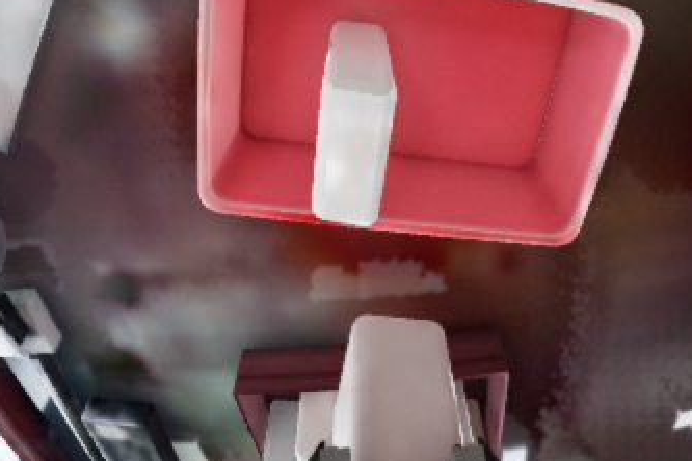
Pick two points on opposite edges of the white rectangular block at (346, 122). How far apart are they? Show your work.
Actual size ≈ 2.0 cm
Edge pixels: (320, 119), (390, 127)
Size in the image = √((390 − 320)² + (127 − 119)²) = 70 px
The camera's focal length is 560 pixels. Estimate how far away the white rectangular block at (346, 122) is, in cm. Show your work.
Distance from the camera = focal length × actual size / size in the image = 560 × 2.0 / 70 = 16.0 cm
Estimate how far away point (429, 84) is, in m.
0.23
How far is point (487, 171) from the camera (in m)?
0.25
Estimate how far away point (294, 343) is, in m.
0.31
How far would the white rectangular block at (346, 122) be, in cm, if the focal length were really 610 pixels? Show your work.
Distance from the camera = focal length × actual size / size in the image = 610 × 2.0 / 70 = 17.4 cm
